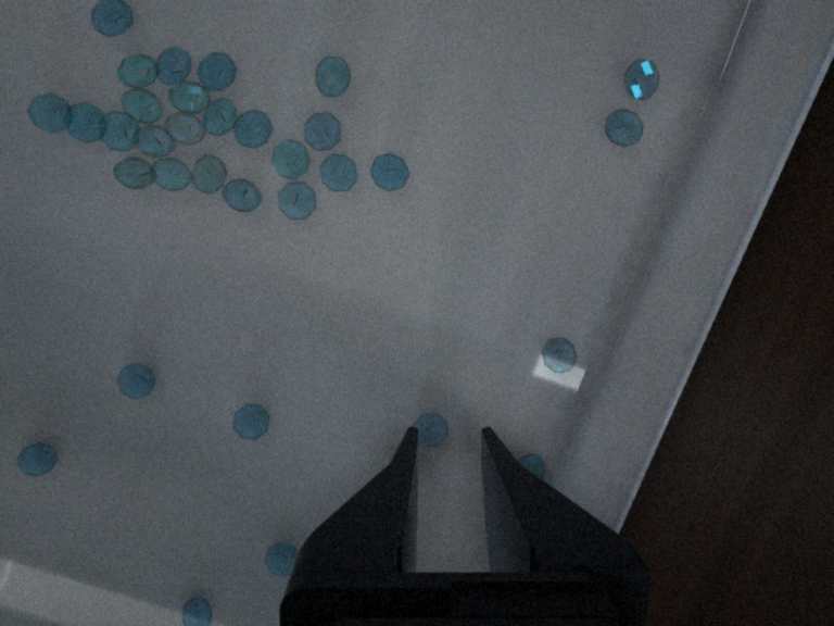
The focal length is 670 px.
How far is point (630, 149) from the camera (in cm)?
19.6
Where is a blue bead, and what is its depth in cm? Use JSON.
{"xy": [291, 198], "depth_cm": 19.0}
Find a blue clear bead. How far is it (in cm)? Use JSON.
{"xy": [433, 427], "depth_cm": 20.4}
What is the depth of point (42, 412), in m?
0.21
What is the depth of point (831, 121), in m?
0.20
